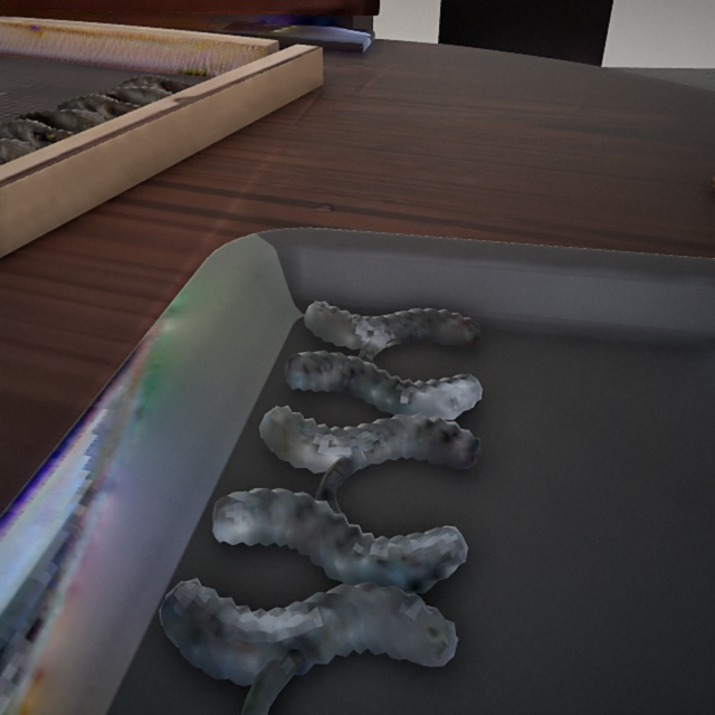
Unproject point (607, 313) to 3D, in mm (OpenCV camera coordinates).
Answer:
(72, -13, 207)

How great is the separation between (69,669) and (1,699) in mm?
12

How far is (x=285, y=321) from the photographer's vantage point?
210 millimetres

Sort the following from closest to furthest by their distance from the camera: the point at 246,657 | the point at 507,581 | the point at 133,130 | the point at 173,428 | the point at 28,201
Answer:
the point at 246,657 < the point at 507,581 < the point at 173,428 < the point at 28,201 < the point at 133,130

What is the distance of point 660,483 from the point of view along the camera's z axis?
0.506 feet

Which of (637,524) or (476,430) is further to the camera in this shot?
(476,430)

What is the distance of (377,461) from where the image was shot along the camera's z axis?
0.158 metres

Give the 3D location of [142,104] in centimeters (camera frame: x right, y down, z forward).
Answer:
(-12.1, -14.2, 40.2)

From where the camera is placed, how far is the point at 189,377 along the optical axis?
16.3 cm

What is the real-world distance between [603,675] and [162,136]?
0.931 ft

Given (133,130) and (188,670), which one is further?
(133,130)

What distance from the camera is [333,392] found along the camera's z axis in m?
0.181

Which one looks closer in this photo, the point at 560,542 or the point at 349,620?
the point at 349,620

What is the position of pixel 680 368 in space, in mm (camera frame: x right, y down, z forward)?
(86, 3, 192)

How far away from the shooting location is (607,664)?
11.8cm

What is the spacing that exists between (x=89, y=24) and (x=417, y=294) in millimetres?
421

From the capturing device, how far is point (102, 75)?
0.484 meters

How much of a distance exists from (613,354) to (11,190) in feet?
0.667

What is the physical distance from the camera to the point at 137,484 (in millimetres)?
138

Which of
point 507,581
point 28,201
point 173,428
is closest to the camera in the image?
point 507,581

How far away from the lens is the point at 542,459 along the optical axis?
6.31 inches

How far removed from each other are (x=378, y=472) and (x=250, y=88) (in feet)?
0.960
